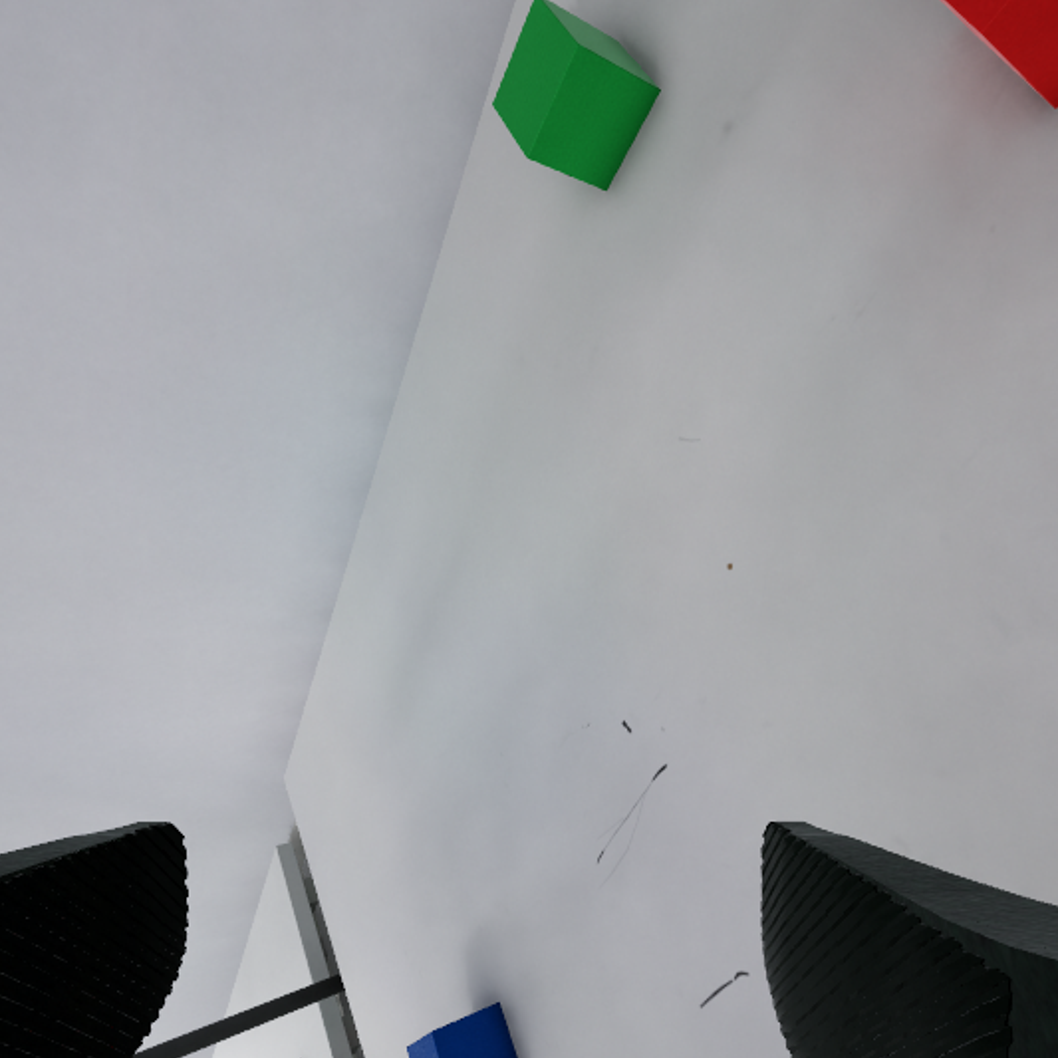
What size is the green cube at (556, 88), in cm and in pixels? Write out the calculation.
True size ~ 6.9 cm
Endpoints: (508, 63), (638, 132)
Size in the image = sqrt((638 - 508)**2 + (132 - 63)**2) = 147 px
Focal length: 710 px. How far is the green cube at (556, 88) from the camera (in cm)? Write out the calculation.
Distance from the camera = focal length * true size / size in the image = 710 * 6.9 / 147 = 33.3 cm
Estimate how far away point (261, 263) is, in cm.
45.3
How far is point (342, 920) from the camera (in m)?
0.703
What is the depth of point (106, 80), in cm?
36.2
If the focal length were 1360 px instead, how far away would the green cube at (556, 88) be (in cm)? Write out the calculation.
Distance from the camera = focal length * true size / size in the image = 1360 * 6.9 / 147 = 63.8 cm
